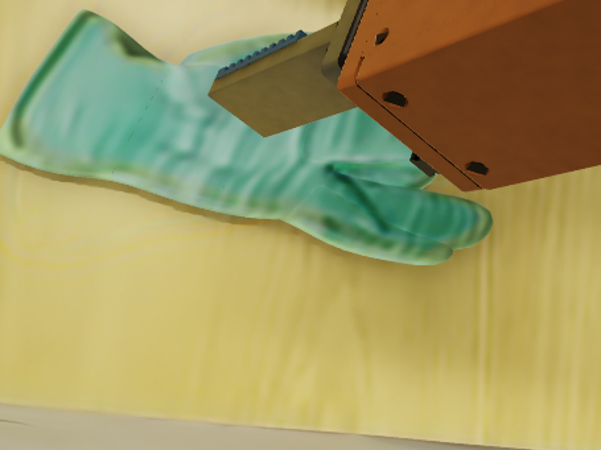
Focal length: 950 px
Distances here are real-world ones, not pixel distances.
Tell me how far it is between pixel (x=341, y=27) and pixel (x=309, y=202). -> 14.2cm
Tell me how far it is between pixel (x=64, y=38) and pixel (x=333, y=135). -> 10.9cm
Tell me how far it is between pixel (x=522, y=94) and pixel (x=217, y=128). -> 19.3cm
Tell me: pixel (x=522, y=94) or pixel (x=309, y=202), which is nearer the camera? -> pixel (x=522, y=94)
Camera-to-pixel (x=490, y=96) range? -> 18.4cm
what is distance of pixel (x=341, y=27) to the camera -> 22.0cm
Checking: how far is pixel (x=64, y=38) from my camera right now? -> 36.3cm
